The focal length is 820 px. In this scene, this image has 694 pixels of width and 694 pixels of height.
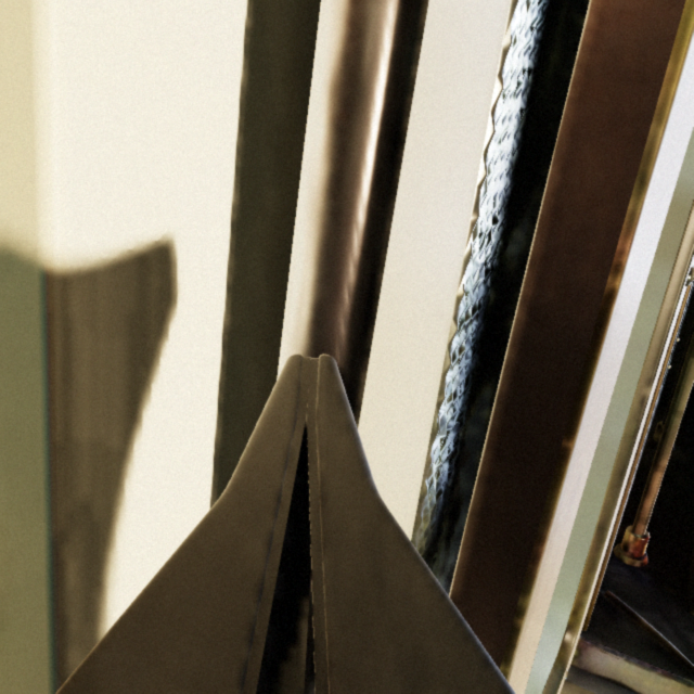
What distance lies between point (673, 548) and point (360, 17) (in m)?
0.367

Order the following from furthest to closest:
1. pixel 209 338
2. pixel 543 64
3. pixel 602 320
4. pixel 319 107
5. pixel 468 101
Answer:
pixel 543 64, pixel 468 101, pixel 209 338, pixel 319 107, pixel 602 320

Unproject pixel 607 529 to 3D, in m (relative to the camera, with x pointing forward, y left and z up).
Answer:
(0.288, -0.092, -0.065)

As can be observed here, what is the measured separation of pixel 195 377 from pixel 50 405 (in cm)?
3.4

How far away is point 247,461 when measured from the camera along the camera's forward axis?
0.281 ft

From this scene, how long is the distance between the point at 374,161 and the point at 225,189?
3.0 cm

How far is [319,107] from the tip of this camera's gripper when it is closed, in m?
0.043

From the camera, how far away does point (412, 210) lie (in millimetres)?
227

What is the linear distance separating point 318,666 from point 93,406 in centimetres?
7.2

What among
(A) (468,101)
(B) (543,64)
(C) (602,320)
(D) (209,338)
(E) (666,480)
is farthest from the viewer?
(E) (666,480)

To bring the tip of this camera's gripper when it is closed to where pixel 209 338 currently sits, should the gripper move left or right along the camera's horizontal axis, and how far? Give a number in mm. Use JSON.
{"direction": "left", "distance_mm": 21}

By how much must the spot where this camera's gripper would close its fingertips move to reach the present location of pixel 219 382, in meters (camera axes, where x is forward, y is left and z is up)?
(0.047, 0.020, -0.001)

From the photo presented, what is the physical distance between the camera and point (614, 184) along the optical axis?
94mm

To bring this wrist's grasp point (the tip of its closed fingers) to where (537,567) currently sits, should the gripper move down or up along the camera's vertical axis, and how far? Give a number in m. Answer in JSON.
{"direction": "down", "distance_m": 0.025}

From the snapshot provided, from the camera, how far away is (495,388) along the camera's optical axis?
394mm

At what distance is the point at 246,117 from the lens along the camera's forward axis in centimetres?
13.9

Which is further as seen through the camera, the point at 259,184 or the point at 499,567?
the point at 259,184

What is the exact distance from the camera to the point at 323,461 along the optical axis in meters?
0.085

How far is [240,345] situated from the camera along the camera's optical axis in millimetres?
159

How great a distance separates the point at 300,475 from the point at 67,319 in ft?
0.147

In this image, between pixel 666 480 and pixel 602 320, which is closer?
pixel 602 320

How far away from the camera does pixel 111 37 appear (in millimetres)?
106

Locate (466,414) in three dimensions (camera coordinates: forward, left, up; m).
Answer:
(0.354, -0.052, -0.029)

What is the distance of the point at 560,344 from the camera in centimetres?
10.3

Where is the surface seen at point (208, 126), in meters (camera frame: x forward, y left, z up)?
(0.130, 0.022, 0.035)

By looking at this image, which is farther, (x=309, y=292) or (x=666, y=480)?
(x=666, y=480)

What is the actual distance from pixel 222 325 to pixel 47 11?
2.62 inches
